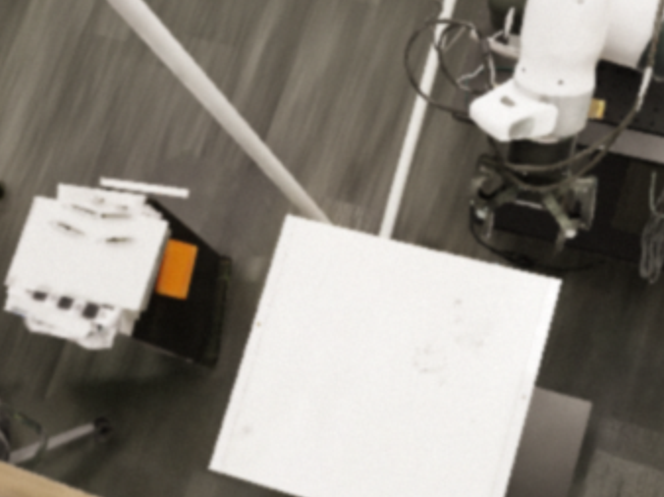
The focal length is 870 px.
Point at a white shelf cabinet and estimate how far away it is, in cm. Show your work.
Position in the image: (336, 405)
Opposite edges: (250, 334), (524, 417)
Apparent size = √((524 − 250)² + (417 − 334)²) = 286 px
Actual size ≈ 30.9 cm
Depth = focal length × actual size / apparent size = 870 × 30.9 / 286 = 94.0 cm
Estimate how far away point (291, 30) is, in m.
2.576
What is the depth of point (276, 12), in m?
2.594
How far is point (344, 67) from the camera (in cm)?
252.7
